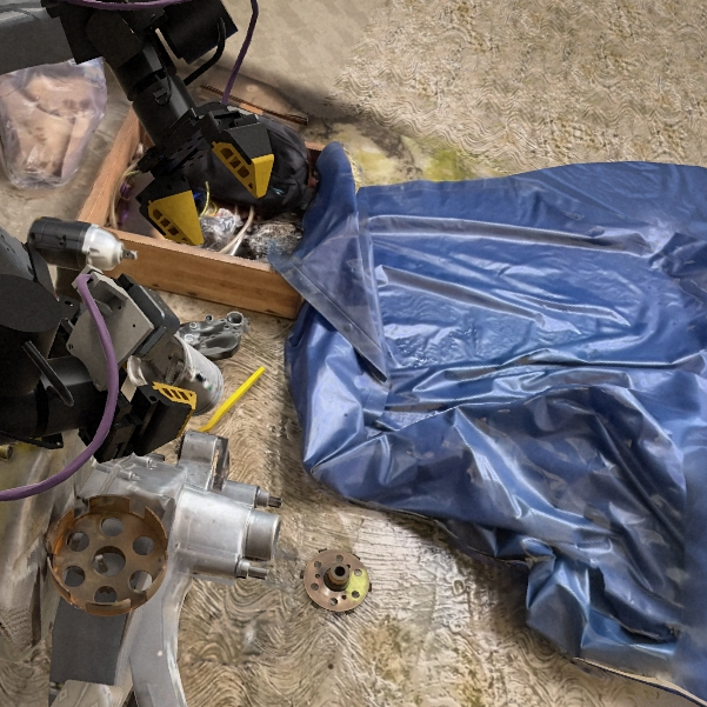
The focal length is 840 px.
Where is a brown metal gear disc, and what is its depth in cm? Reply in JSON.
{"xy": [331, 569], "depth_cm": 118.1}
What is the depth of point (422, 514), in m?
1.237
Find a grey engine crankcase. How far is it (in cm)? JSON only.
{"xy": [92, 692], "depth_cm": 79.0}
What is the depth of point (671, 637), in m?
1.113
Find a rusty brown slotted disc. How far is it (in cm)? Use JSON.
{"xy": [86, 524], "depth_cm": 77.1}
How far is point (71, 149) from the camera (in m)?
1.530
